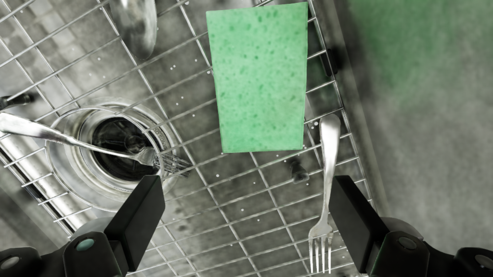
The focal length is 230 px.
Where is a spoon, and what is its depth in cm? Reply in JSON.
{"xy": [126, 17], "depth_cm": 19.0}
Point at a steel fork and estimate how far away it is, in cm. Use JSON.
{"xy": [328, 146], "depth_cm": 22.2}
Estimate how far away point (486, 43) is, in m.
0.081
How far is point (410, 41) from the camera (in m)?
0.115
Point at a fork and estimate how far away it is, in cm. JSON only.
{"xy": [18, 122], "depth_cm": 22.6}
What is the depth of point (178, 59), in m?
0.234
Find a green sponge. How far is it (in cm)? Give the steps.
Pixel: (252, 80)
Opposite edges: (256, 6), (270, 150)
Apparent size = sqrt((270 - 256)^2 + (150 - 6)^2) = 145 px
Physical size ≈ 11.7 cm
Distance from the camera = focal length * physical size / apparent size = 230 * 11.7 / 145 = 18.6 cm
